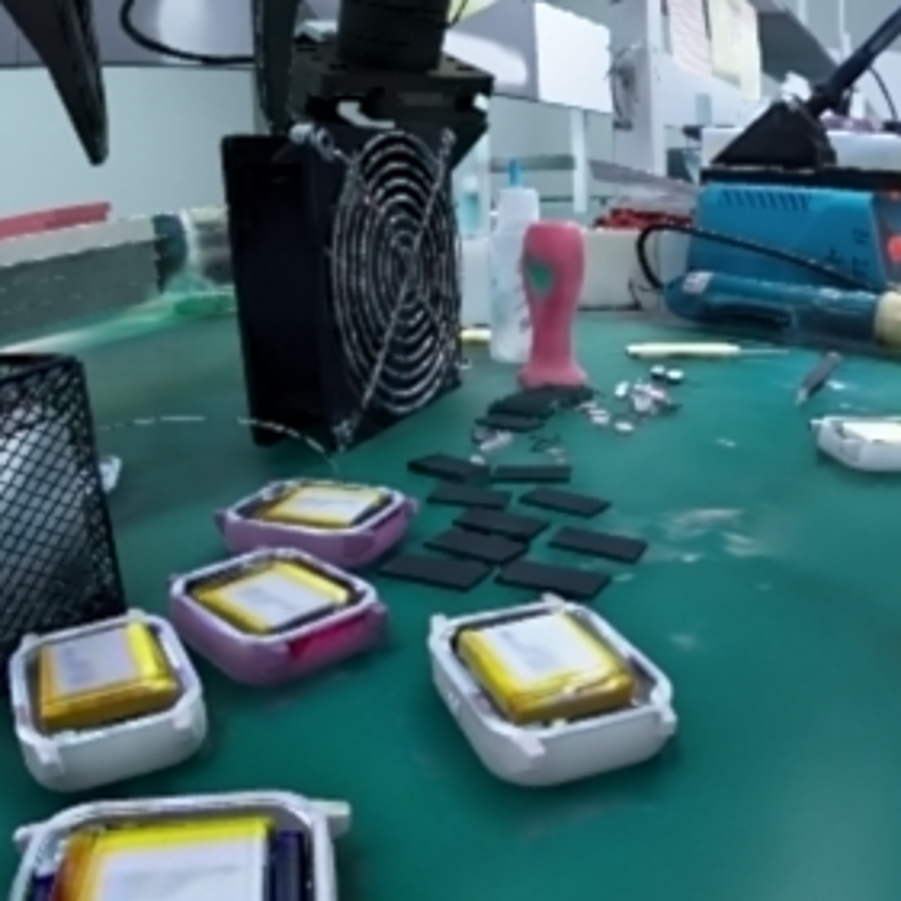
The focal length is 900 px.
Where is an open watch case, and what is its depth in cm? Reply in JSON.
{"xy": [235, 614], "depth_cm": 18.6}
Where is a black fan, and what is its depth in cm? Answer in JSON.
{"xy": [367, 303], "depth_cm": 32.1}
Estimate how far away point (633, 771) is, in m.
0.150
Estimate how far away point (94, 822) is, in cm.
12.9
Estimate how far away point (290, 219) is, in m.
0.301
